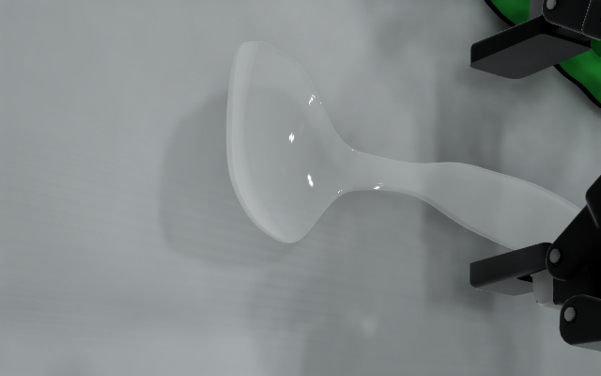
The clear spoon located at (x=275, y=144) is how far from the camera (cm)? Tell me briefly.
Approximately 60.9 cm.
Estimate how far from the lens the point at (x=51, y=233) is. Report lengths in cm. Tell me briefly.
About 56.0 cm from the camera.
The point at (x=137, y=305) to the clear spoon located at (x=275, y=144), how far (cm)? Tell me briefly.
Roughly 7.2 cm in a straight line.
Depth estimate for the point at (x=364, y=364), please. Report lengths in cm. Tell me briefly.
Looks like 61.4 cm.
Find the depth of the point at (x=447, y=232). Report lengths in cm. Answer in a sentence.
I'd estimate 64.5 cm.
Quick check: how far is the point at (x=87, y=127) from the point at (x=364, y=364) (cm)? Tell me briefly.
approx 11.4 cm
